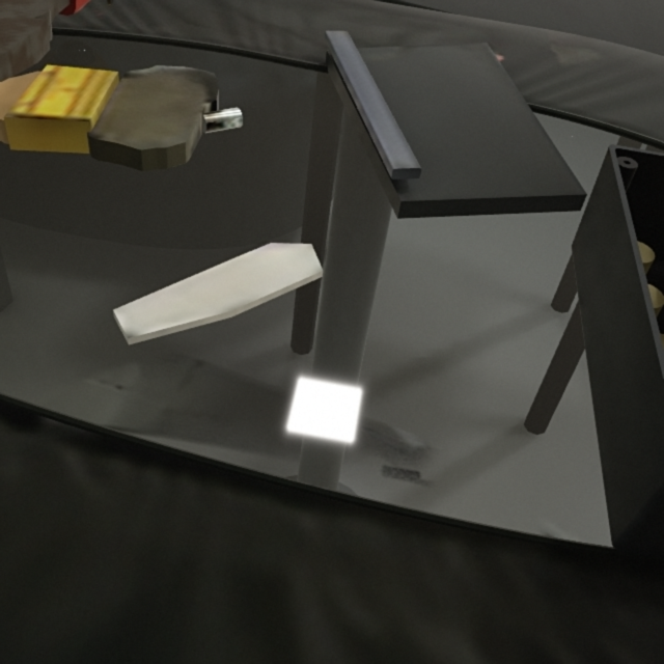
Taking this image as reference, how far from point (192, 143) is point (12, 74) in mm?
97

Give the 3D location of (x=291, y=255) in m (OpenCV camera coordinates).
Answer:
(-0.015, -0.028, 0.278)

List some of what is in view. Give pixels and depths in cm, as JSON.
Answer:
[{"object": "short silver cylinder", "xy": [213, 117], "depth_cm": 33.5}, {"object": "black rectangular cover", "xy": [465, 130], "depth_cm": 35.0}, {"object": "paint brush", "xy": [149, 113], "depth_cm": 32.7}]

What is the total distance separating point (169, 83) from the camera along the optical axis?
1.142 feet

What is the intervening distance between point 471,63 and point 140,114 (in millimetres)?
181

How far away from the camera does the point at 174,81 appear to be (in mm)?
350

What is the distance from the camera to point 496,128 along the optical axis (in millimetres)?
354

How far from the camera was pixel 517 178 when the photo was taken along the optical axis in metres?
0.324

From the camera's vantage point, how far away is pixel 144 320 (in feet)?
0.808

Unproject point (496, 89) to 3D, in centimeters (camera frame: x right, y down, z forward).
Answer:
(8.3, -12.2, 38.4)

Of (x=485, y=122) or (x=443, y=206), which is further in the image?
(x=485, y=122)

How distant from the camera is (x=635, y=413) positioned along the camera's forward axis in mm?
207

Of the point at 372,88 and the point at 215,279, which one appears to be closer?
the point at 215,279

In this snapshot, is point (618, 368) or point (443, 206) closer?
point (618, 368)

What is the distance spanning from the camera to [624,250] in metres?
0.240

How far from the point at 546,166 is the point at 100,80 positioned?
0.200 m

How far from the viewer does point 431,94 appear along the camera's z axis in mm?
372

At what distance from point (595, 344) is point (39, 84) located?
25.0 centimetres
